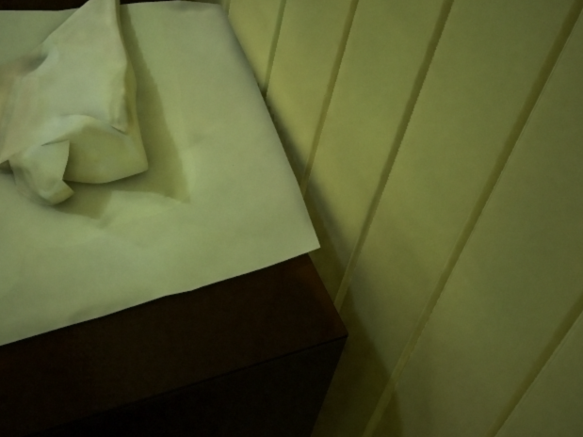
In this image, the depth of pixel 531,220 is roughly 60.1 cm.
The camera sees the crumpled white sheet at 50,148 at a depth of 81.6 cm.
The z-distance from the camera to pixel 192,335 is 77.7 cm.
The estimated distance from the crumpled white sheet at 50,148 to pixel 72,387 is 17.9 cm.
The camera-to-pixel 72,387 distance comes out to 74.1 cm.
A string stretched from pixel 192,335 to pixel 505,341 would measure 22.5 cm.
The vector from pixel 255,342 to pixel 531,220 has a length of 24.9 cm.
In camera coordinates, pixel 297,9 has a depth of 81.1 cm.
